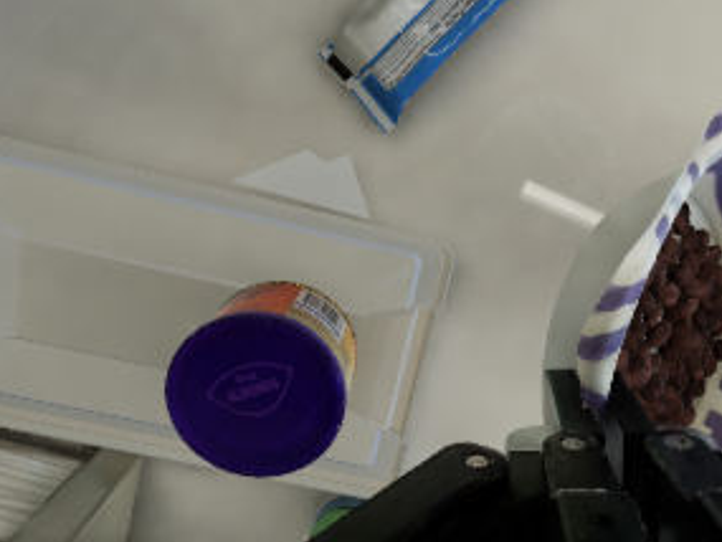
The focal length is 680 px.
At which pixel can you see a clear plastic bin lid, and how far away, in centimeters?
[26, 363], 42.7 centimeters

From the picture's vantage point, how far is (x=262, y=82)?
0.37 m

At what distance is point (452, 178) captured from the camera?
1.228 ft

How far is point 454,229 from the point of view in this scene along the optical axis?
381 mm

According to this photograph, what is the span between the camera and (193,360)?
341 millimetres

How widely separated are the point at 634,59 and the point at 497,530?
0.31m

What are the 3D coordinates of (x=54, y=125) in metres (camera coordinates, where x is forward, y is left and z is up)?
(0.393, 0.156, 0.076)

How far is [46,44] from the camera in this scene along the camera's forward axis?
0.38m

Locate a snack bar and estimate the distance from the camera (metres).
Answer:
[381,56], 0.347 metres

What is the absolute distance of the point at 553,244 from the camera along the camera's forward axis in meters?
0.38

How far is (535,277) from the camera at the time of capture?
0.38 metres

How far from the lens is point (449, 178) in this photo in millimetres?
374

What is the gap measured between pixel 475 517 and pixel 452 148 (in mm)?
281

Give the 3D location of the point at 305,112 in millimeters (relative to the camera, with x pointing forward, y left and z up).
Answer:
(375, 25, 83)
